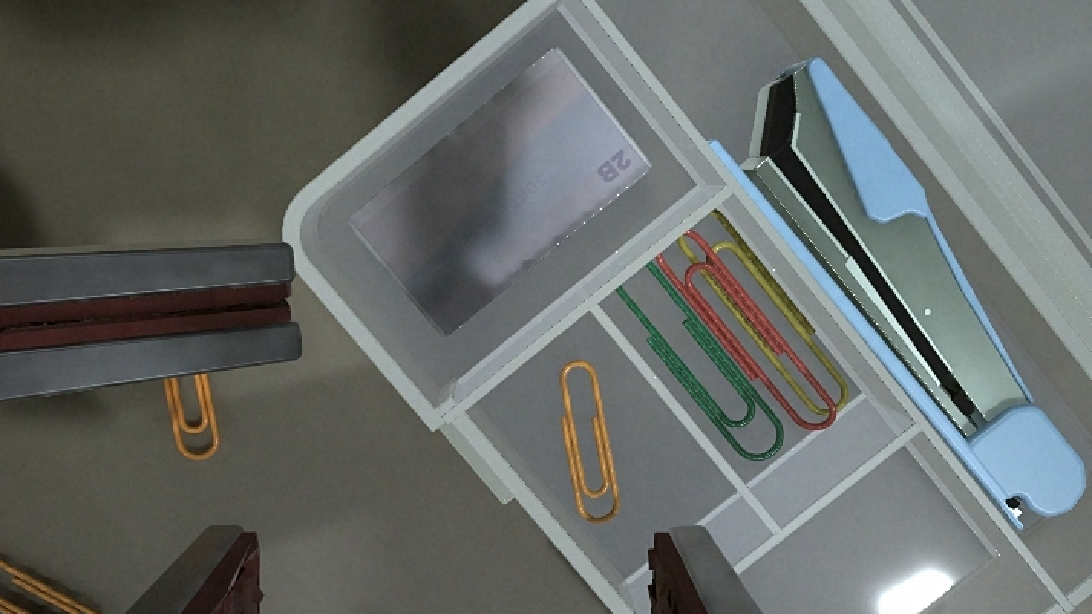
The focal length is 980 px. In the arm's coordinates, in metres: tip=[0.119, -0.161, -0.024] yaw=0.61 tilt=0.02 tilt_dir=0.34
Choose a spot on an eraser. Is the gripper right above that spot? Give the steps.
Eraser: at (527, 141)
Where the gripper would land: (465, 470)
Error right in the image ≈ 0.011 m
Error up in the image ≈ 0.065 m
Image right, in the arm's axes = (cos(yaw), sin(yaw)) = (cos(0.61), sin(0.61)) = (0.820, 0.573)
Image up, in the arm's axes = (-sin(yaw), cos(yaw)) = (-0.573, 0.820)
Move = error right × image right + error up × image up = 0.011 × (0.820, 0.573) + 0.065 × (-0.573, 0.820) = (-0.028, 0.060) m
New position = tip + move = (0.119, -0.161) + (-0.028, 0.060) = (0.091, -0.101) m
Distance to move = √((-0.028)² + 0.060²) = 0.066 m
Lined up (within 0.02 m)? 0.066 ≥ 0.02, so no
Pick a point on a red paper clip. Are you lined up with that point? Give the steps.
Red paper clip: at (742, 360)
Where the gripper would land: (465, 470)
Error right in the image ≈ 0.054 m
Error up in the image ≈ 0.023 m
Image right, in the arm's axes = (cos(yaw), sin(yaw)) = (cos(0.61), sin(0.61)) = (0.820, 0.573)
Image up, in the arm's axes = (-sin(yaw), cos(yaw)) = (-0.573, 0.820)
Move = error right × image right + error up × image up = 0.054 × (0.820, 0.573) + 0.023 × (-0.573, 0.820) = (0.031, 0.050) m
New position = tip + move = (0.119, -0.161) + (0.031, 0.050) = (0.150, -0.111) m
Distance to move = √(0.031² + 0.050²) = 0.059 m
Lined up (within 0.02 m)? 0.059 ≥ 0.02, so no
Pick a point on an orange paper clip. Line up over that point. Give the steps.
Orange paper clip: at (55, 591)
Where the gripper would land: (465, 470)
Error right in the image ≈ -0.081 m
Error up in the image ≈ -0.023 m
Image right, in the arm's axes = (cos(yaw), sin(yaw)) = (cos(0.61), sin(0.61)) = (0.820, 0.573)
Image up, in the arm's axes = (-sin(yaw), cos(yaw)) = (-0.573, 0.820)
Move = error right × image right + error up × image up = -0.081 × (0.820, 0.573) + (-0.023) × (-0.573, 0.820) = (-0.053, -0.065) m
New position = tip + move = (0.119, -0.161) + (-0.053, -0.065) = (0.066, -0.226) m
Distance to move = √((-0.053)² + (-0.065)²) = 0.084 m
Lined up before the move (within 0.02 m)? 0.084 ≥ 0.02, so no
